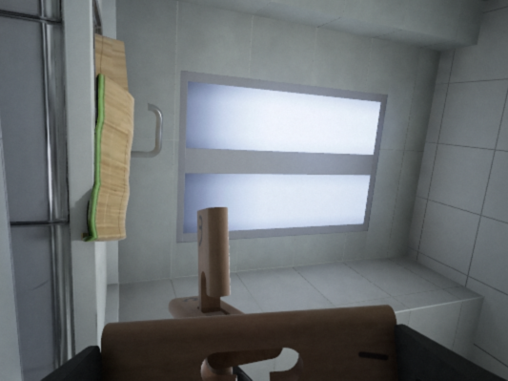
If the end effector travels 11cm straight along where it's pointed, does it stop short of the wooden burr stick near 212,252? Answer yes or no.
No.
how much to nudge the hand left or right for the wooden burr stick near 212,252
Left: 1.4cm.
